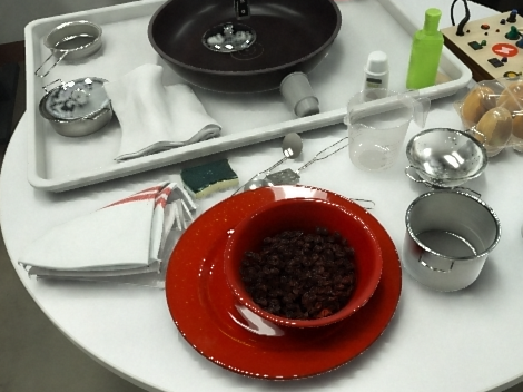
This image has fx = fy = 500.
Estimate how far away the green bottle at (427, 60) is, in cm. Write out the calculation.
Real size ≈ 4.3 cm
Opposite edges: (409, 57), (439, 62)
Size in the image = sqrt((439 - 409)^2 + (62 - 57)^2) = 30 px
Distance = focal length * real size / size in the image = 500 * 4.3 / 30 = 71.7 cm
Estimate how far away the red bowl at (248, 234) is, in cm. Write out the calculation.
Real size ≈ 16.1 cm
Opposite edges: (223, 262), (381, 262)
Size in the image = 381 - 223 = 158 px
Distance = focal length * real size / size in the image = 500 * 16.1 / 158 = 50.9 cm
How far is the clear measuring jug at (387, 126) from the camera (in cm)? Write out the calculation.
Real size ≈ 10.3 cm
Opposite edges: (387, 89), (387, 170)
Size in the image = 170 - 89 = 81 px
Distance = focal length * real size / size in the image = 500 * 10.3 / 81 = 63.6 cm
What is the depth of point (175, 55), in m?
0.84
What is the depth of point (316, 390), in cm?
48.3
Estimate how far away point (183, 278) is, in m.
0.55
